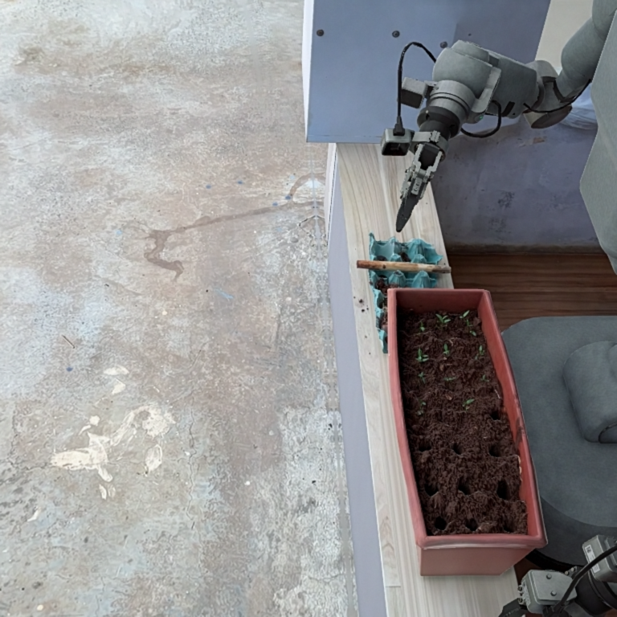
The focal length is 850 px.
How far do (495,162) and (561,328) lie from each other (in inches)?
21.85

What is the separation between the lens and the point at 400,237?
1852 mm

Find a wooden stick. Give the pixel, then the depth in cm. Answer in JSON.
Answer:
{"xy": [386, 267], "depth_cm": 171.8}

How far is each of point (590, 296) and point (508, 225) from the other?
31.1cm

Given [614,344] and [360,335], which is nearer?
[360,335]

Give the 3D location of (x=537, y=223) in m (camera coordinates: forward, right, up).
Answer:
(2.495, 0.671, 0.248)

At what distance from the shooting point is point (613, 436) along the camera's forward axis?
5.809 feet

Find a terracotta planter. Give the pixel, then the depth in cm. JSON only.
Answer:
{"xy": [478, 549], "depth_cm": 123.4}

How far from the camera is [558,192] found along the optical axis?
2409mm

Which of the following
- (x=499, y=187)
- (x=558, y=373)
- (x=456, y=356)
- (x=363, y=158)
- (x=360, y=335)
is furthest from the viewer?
(x=499, y=187)

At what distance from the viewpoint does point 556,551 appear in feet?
5.805

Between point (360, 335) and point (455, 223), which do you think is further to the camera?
point (455, 223)

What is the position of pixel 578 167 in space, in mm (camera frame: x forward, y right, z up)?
(2345, 741, 388)

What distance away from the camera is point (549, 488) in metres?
1.728

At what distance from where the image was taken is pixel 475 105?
4.472 feet

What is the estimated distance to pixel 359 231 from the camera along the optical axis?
1.856m

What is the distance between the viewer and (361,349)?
5.363ft

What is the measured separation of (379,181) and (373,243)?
0.868 feet

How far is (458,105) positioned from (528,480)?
59.0 centimetres
